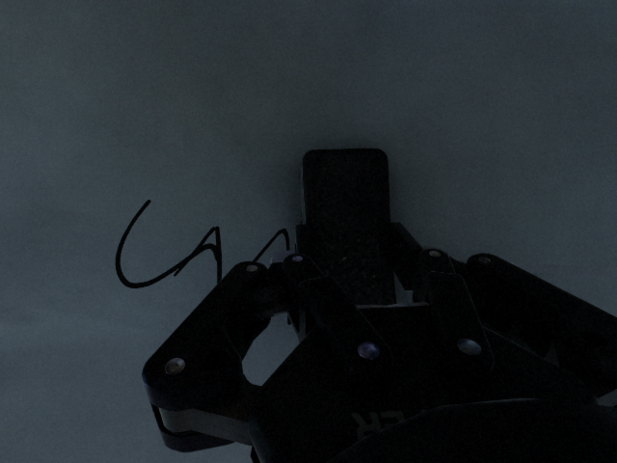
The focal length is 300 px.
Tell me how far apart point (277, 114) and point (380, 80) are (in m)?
0.077

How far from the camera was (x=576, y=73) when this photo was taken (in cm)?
21.4

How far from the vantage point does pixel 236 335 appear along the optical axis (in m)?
0.101

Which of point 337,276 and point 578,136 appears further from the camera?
point 578,136

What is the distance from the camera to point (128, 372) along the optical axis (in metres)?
0.180

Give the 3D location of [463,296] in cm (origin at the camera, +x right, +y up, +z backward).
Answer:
(4.8, -2.0, -9.3)

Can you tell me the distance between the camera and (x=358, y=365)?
0.070 m

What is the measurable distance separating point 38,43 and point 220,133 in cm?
14.9

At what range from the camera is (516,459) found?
0.034 meters

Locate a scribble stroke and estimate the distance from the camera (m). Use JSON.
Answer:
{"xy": [120, 249], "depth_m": 0.191}

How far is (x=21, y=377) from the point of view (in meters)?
0.179

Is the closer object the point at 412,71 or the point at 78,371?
the point at 78,371

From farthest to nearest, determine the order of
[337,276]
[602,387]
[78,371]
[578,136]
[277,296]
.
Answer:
[578,136], [78,371], [337,276], [277,296], [602,387]

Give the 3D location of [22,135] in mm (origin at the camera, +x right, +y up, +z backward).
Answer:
(-194, 65, -203)

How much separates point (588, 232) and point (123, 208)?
0.304m

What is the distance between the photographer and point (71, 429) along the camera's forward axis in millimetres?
175

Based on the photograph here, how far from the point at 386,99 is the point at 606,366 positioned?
18.4 centimetres

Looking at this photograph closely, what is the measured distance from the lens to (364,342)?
0.247 feet
